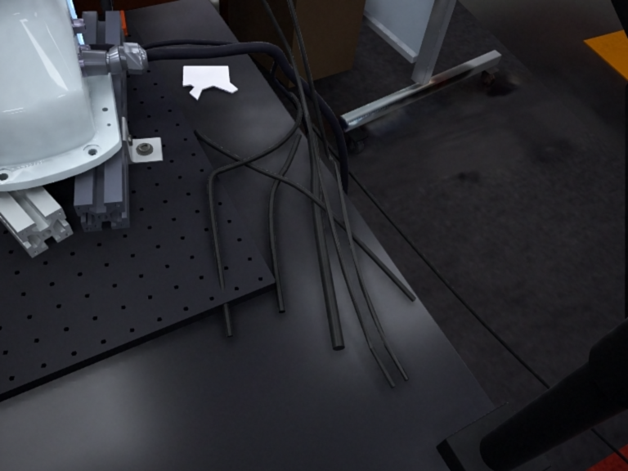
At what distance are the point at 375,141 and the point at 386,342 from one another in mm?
1282

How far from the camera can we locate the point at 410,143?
5.762 ft

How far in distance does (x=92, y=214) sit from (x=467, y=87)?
65.63 inches

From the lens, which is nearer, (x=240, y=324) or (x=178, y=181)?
(x=240, y=324)

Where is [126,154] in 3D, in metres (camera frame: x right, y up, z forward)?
(-0.200, 0.086, 0.601)

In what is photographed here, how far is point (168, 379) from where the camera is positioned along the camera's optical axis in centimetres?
50.1

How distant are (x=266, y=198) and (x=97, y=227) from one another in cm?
18.0

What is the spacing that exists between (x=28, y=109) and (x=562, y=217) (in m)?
1.52

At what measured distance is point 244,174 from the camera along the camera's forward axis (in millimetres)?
646

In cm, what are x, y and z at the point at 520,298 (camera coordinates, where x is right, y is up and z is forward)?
(53.8, -16.5, 146.8)

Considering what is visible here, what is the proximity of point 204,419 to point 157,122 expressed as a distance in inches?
13.65

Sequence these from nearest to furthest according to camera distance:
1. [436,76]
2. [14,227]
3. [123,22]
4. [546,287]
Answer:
[14,227] < [123,22] < [546,287] < [436,76]

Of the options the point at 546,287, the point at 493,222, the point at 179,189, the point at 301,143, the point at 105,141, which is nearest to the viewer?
the point at 105,141

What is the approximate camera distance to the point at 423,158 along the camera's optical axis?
1.73 m

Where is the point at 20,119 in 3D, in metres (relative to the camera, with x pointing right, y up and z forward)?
(-0.254, 0.100, 0.489)

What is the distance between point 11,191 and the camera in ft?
1.78

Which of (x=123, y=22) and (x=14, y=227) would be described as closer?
(x=14, y=227)

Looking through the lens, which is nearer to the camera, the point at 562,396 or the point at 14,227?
the point at 562,396

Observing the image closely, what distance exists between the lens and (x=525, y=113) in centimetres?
190.1

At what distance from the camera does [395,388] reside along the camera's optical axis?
51.9 centimetres

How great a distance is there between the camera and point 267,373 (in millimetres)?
514

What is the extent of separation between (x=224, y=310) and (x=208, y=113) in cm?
28.2

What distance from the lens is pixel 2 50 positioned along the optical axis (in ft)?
1.57
